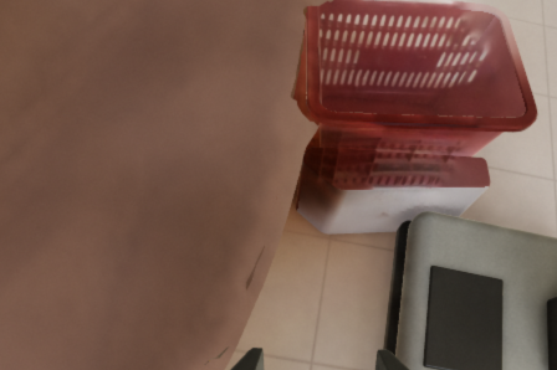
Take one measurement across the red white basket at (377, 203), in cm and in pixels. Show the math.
Physical span ≈ 38.9 cm
Edges: (298, 189), (474, 200)
Apparent span = √((474 − 298)² + (200 − 189)²) = 176 px
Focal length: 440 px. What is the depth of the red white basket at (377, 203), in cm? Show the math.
Depth = focal length × physical span / apparent span = 440 × 38.9 / 176 = 97.2 cm
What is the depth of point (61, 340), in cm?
17.1
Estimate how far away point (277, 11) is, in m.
0.251
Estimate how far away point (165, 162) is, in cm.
20.7
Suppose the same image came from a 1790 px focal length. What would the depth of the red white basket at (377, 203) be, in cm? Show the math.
Depth = focal length × physical span / apparent span = 1790 × 38.9 / 176 = 395.6 cm
